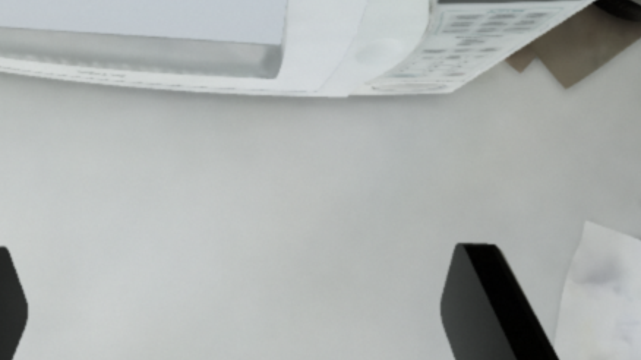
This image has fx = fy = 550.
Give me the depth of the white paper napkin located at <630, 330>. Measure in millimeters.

The depth is 542 mm.

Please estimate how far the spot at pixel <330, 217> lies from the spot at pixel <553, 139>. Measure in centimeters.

They're about 22.6 cm apart.

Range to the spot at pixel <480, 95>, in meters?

0.552 m, roughly.

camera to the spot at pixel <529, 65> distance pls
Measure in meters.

That's 0.560 m.

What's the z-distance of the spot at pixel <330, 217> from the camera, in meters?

I'd estimate 0.527 m.

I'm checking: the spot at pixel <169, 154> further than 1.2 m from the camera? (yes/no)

No.

